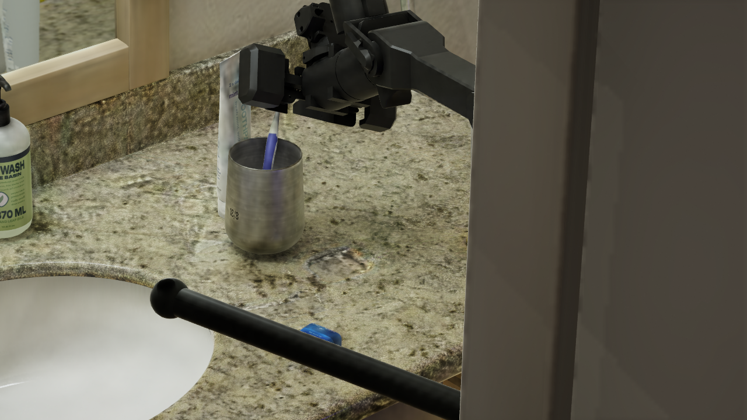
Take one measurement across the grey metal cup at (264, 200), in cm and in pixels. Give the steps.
Real span ≈ 12.8 cm
Edge pixels: (264, 137), (264, 254)
Apparent span = 254 − 137 = 117 px
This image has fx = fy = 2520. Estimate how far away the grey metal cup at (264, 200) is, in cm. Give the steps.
Distance = focal length × real span / apparent span = 2520 × 12.8 / 117 = 275.7 cm
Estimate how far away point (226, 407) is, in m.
2.451
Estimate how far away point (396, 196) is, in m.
2.846
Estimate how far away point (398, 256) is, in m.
2.725
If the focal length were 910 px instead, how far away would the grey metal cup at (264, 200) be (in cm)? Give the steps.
Distance = focal length × real span / apparent span = 910 × 12.8 / 117 = 99.6 cm
